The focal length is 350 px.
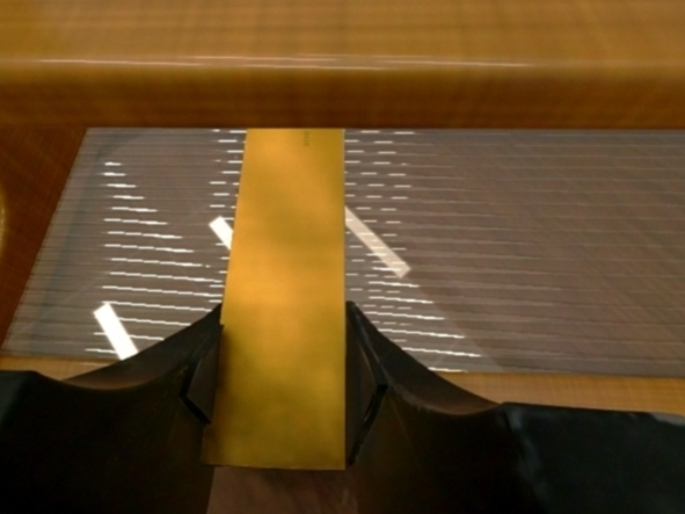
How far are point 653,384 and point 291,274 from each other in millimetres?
161

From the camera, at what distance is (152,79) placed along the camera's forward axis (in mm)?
38

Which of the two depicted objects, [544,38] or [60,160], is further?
[60,160]

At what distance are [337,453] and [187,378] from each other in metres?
0.046

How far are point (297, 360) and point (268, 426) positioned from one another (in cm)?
1.9

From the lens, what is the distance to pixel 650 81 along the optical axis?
0.139 ft

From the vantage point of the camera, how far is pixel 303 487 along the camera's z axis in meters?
0.165

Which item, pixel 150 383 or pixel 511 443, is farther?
pixel 150 383

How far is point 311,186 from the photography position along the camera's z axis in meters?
0.126

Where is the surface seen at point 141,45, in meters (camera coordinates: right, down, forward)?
(-0.024, -0.025, 0.038)

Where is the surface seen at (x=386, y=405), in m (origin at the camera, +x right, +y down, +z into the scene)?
(0.009, 0.032, 0.081)

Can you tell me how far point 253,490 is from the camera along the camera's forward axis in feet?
0.533

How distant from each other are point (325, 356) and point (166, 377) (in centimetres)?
4.8

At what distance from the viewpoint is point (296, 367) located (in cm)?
10.3

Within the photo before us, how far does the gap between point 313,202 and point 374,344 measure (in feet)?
0.170

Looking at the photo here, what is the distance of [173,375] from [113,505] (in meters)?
0.025

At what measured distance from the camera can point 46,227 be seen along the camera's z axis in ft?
0.580

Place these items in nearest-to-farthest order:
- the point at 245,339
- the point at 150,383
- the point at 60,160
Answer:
the point at 150,383
the point at 245,339
the point at 60,160

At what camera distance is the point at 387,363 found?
9.0 centimetres

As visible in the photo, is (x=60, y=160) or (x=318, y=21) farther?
(x=60, y=160)

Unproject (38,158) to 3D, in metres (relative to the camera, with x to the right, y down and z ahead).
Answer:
(-0.161, -0.052, 0.169)

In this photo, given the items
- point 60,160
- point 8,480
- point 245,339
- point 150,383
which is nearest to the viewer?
point 8,480

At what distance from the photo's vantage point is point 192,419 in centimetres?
8.8
